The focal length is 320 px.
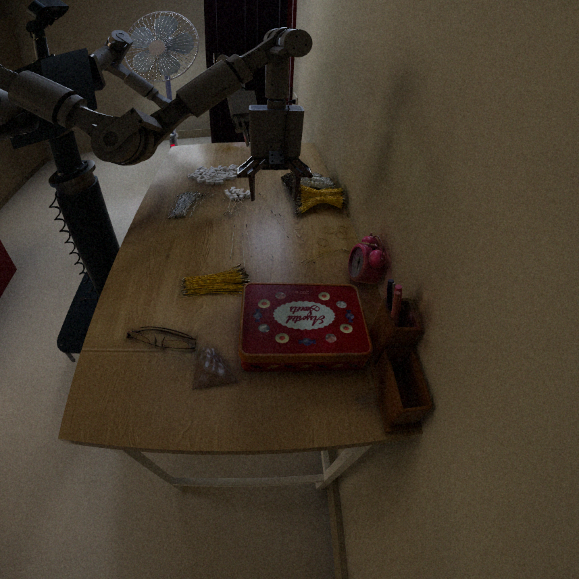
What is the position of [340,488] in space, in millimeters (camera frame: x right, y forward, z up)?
(179, 913, -657)

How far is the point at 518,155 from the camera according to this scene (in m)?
0.255

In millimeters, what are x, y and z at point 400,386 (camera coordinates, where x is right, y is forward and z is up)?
(193, 510, -162)

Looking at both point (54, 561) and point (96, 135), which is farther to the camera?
point (54, 561)

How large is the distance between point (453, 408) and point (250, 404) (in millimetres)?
306

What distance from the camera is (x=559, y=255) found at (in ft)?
0.713

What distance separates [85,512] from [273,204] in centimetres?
129.6

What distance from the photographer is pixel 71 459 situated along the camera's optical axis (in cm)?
95.3

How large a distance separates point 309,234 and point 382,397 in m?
0.449

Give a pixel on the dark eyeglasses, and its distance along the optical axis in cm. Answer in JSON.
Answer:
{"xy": [171, 343], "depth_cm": 51.7}

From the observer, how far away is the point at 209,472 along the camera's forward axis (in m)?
1.018

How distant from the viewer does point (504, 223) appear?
11.52 inches

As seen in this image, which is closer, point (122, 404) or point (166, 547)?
point (122, 404)

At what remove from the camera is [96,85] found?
30.74 inches

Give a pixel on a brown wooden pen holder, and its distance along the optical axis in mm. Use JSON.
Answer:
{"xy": [410, 396], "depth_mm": 496}

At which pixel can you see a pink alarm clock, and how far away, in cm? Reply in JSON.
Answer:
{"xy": [362, 271], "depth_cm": 62.9}

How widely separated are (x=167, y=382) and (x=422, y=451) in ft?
1.453

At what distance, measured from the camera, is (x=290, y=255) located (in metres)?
0.735

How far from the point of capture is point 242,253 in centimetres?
73.1

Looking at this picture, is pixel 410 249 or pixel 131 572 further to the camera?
pixel 131 572

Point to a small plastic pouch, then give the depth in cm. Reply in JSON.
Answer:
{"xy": [207, 360], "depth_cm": 52.1}
